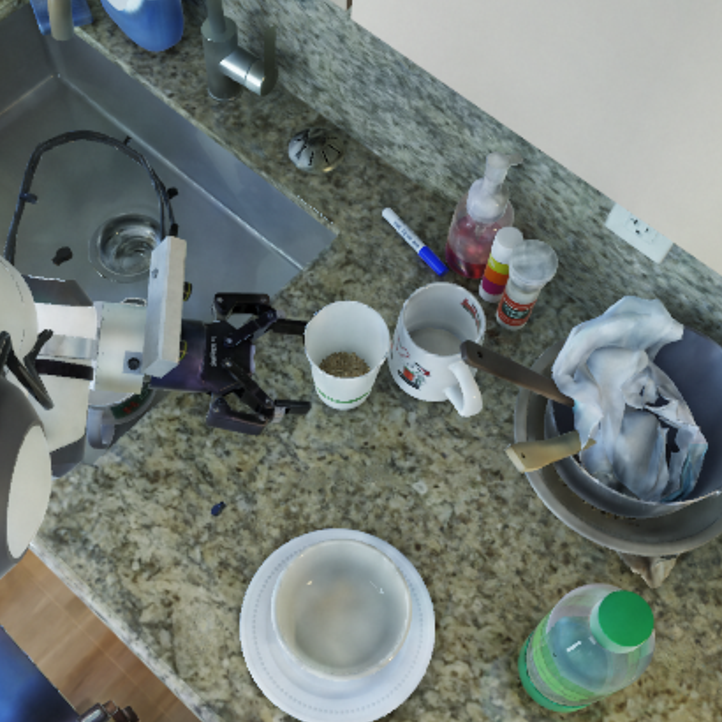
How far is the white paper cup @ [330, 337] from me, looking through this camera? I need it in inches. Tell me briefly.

I'd say 42in.

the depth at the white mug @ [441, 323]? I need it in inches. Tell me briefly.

It's 44in away.

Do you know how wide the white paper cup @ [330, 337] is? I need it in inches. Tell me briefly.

Approximately 3in.

